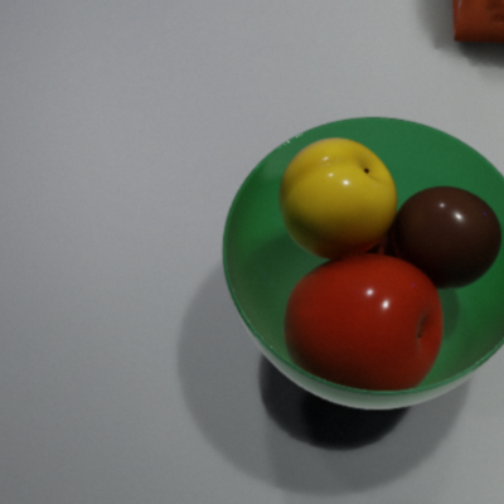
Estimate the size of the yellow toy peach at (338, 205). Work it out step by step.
Real size ≈ 5.9 cm
Edge pixels: (323, 139), (351, 255)
Apparent size = √((351 − 323)² + (255 − 139)²) = 119 px
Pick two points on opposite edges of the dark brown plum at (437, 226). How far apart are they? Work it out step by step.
Real size ≈ 5.4 cm
Edge pixels: (406, 200), (489, 269)
Apparent size = √((489 − 406)² + (269 − 200)²) = 108 px
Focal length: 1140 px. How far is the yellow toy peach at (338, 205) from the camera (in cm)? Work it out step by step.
Distance from the camera = focal length × real size ÷ apparent size = 1140 × 5.9 ÷ 119 = 56.5 cm
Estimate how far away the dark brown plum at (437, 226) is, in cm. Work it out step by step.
Distance from the camera = focal length × real size ÷ apparent size = 1140 × 5.4 ÷ 108 = 57.0 cm
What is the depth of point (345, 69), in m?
0.709
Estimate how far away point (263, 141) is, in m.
0.681
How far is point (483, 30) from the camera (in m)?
0.716
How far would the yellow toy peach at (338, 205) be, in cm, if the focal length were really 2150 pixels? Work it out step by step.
Distance from the camera = focal length × real size ÷ apparent size = 2150 × 5.9 ÷ 119 = 106.6 cm
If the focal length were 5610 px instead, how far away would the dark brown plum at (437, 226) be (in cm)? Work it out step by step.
Distance from the camera = focal length × real size ÷ apparent size = 5610 × 5.4 ÷ 108 = 280.5 cm
